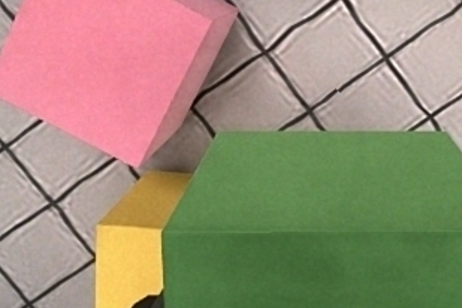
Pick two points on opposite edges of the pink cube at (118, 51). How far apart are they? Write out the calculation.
True size ~ 8.4 cm
Endpoints: (22, 3), (197, 92)
Size in the image = sqrt((197 - 22)**2 + (92 - 3)**2) = 196 px
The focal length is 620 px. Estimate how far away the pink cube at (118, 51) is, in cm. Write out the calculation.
Depth = focal length * true size / size in the image = 620 * 8.4 / 196 = 26.6 cm
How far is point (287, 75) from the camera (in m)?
0.313
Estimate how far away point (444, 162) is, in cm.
15.6
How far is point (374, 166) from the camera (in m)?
0.153
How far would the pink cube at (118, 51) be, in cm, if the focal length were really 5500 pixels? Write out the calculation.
Depth = focal length * true size / size in the image = 5500 * 8.4 / 196 = 235.7 cm
